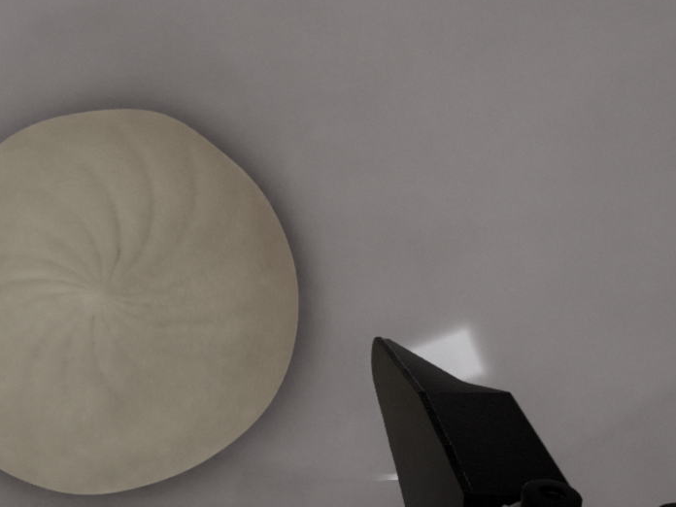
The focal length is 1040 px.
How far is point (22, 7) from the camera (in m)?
0.232
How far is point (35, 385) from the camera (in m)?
0.180
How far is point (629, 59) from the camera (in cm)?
23.3
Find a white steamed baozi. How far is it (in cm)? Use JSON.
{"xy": [72, 369], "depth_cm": 17.8}
